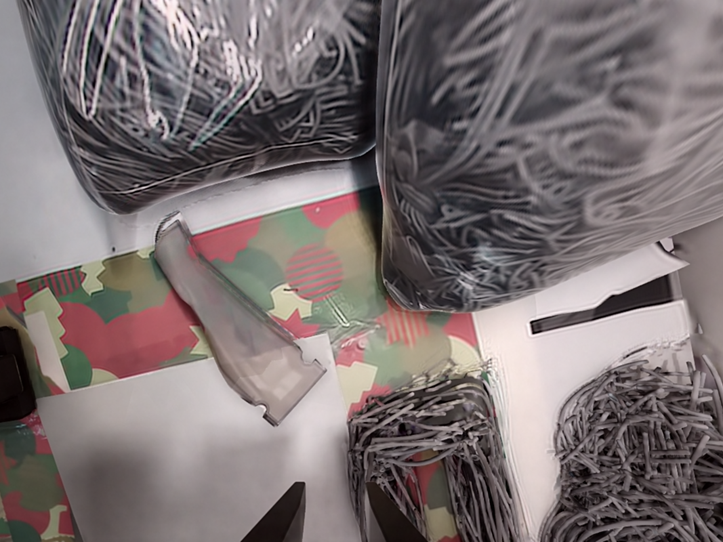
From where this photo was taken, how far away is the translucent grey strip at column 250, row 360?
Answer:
Close to 17.9 centimeters.
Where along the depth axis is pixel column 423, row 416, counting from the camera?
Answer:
About 17.5 centimeters.
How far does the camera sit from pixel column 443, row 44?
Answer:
Around 7.6 centimeters.
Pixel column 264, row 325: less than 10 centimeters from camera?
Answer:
no
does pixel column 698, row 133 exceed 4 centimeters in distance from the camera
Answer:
yes
